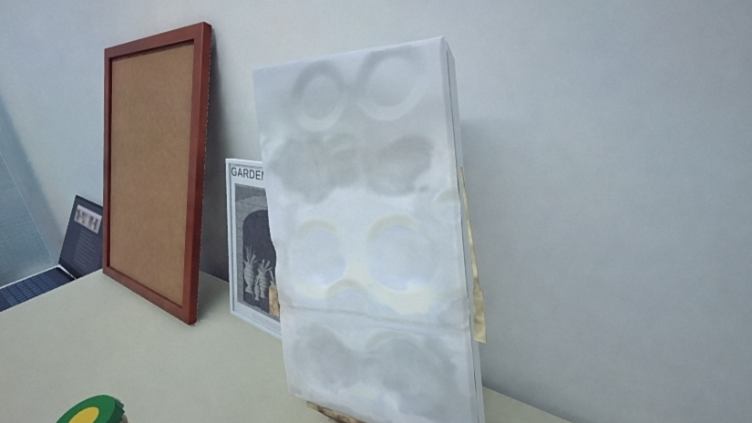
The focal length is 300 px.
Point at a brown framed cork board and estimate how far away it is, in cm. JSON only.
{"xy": [166, 203], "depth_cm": 47.2}
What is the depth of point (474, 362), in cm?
21.8
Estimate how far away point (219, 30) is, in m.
0.40
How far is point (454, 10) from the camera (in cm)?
25.2
